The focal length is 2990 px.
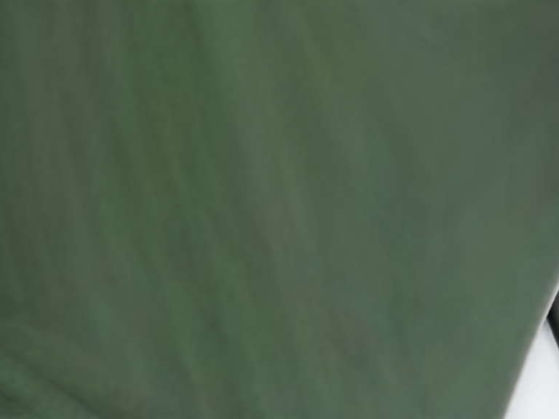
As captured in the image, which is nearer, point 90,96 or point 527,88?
point 90,96

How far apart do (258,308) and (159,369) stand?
0.024m

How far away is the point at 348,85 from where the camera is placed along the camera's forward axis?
0.621 m

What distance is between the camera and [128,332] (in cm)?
61.0

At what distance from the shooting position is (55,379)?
613mm

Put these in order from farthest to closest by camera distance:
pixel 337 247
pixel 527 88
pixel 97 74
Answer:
1. pixel 527 88
2. pixel 337 247
3. pixel 97 74

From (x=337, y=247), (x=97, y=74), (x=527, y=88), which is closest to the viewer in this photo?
(x=97, y=74)

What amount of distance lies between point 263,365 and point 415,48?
75 mm

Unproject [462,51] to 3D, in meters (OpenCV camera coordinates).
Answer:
(0.040, -0.034, 0.649)

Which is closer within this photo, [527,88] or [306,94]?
[306,94]

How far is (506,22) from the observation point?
662 millimetres

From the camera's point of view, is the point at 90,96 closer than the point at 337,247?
Yes

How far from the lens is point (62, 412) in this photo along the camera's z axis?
61.2cm

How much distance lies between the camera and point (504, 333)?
2.188ft

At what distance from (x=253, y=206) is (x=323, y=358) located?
0.040 m

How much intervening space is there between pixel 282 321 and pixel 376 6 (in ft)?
0.225

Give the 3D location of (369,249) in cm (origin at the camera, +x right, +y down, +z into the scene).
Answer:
(1.9, 0.8, 63.3)

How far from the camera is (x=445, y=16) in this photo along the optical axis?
2.113 feet

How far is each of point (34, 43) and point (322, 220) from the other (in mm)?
79

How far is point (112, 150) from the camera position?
59.3 centimetres

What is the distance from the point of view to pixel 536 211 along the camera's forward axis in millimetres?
674

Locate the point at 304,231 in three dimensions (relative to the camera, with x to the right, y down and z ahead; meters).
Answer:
(0.005, 0.005, 0.620)
